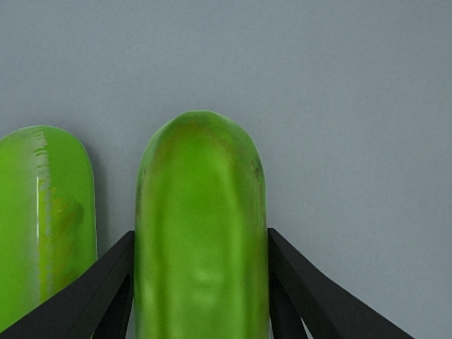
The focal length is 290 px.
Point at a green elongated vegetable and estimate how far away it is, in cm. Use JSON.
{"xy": [182, 304], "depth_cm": 8.2}
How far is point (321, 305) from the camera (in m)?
0.062
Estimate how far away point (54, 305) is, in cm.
6.4
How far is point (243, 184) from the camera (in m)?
0.090
